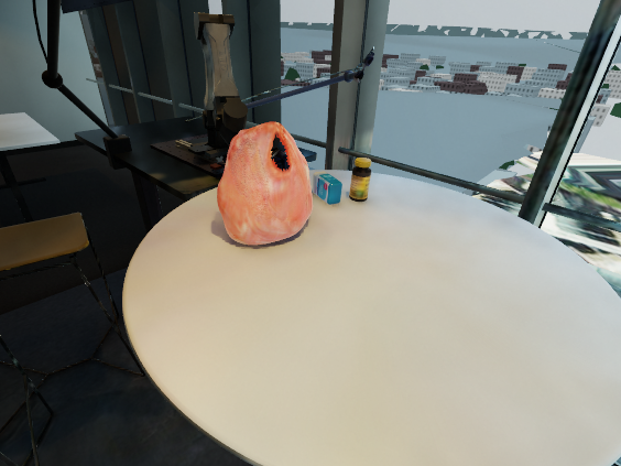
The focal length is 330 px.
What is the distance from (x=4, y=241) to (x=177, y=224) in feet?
3.582

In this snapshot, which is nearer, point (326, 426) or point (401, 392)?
point (326, 426)

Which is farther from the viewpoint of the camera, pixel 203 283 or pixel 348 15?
pixel 348 15

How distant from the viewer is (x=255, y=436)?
1.115 ft

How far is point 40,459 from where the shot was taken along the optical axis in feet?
4.076

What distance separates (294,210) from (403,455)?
0.431 metres

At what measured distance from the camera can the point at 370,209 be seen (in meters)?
0.828

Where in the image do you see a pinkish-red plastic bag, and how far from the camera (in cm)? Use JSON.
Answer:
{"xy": [252, 213], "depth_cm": 61.1}

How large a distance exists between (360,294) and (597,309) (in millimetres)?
391

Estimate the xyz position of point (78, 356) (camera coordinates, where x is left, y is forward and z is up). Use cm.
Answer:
(120.2, 166.1, -63.8)

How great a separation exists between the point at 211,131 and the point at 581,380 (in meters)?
1.106

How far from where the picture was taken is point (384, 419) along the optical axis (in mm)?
366

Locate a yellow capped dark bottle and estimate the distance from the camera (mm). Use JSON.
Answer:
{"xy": [356, 192], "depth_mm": 849}

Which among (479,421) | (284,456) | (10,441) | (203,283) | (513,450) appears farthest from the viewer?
(10,441)

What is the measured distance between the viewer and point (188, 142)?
48.81 inches

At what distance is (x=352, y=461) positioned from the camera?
0.327m

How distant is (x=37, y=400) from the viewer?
144.8 centimetres

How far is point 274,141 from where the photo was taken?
0.881 meters

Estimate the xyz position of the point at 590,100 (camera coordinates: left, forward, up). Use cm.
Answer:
(-95.6, 114.0, 45.2)
